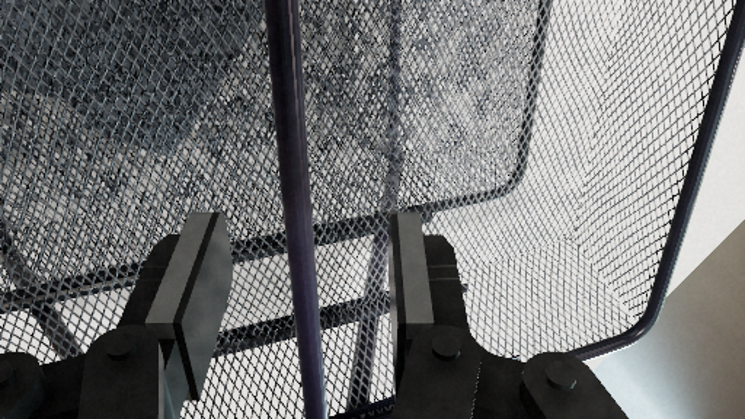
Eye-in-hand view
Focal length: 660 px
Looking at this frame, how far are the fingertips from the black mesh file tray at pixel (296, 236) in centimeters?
1.3
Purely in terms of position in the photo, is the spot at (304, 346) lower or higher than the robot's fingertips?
lower
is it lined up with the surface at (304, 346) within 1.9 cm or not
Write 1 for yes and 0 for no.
0
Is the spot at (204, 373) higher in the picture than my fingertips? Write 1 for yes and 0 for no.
0
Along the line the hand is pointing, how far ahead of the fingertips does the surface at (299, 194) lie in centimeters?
1.3
